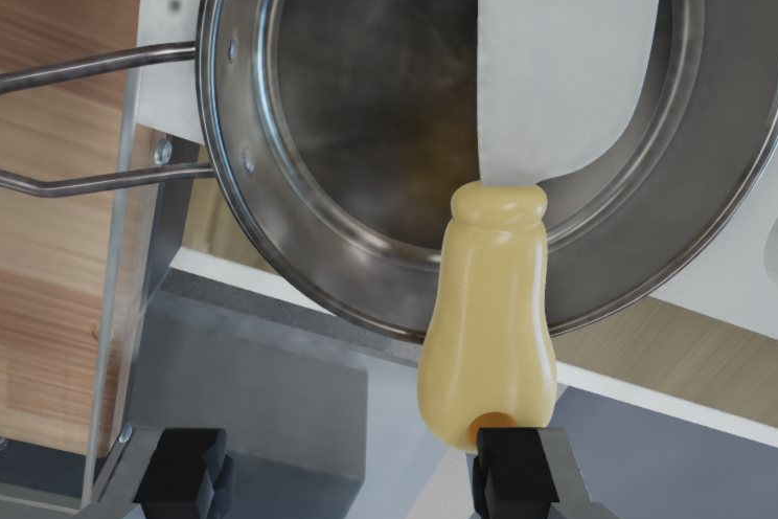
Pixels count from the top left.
(1) Which one is the hand closer to, the open drawer @ (723, 419) or the toy knife @ (561, 106)?
Solution: the toy knife
(2) The gripper must shift which way to line up with the point at (40, 201), left or right?
Solution: left
(3) Identify whether the point at (692, 171) is left or right of the gripper in the image.
Solution: right
(4) Along the line the hand is pointing, how far ahead of the fingertips does the point at (40, 201) lie? No need to be exact.
Solution: about 7 centimetres
(5) What's the distance between the gripper's fingertips and the point at (355, 170)? No need to be exact.
Solution: about 6 centimetres
(6) Would the hand remain short of the point at (692, 171) following a 4.9 centimetres forward move along its axis? Reply YES or NO.
Solution: NO
